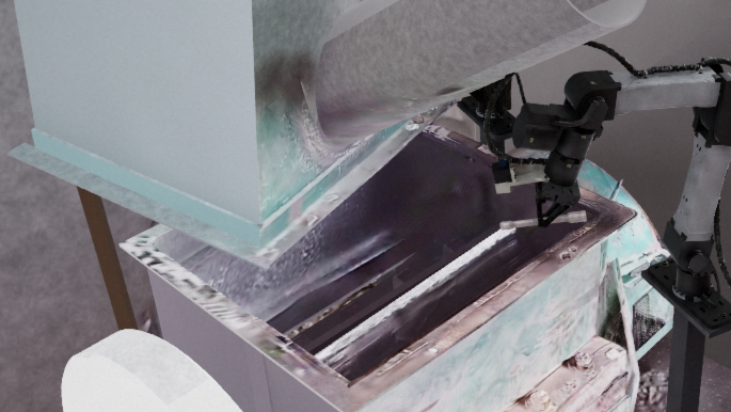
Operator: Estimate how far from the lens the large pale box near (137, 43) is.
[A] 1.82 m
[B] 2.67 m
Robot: [A] 1.82 m
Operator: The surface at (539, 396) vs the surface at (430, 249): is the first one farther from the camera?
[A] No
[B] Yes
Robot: [A] No
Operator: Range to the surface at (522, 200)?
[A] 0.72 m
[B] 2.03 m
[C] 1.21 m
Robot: [B] 2.03 m
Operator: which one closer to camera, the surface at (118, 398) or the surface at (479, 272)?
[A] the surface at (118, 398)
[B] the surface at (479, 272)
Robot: [A] the surface at (118, 398)
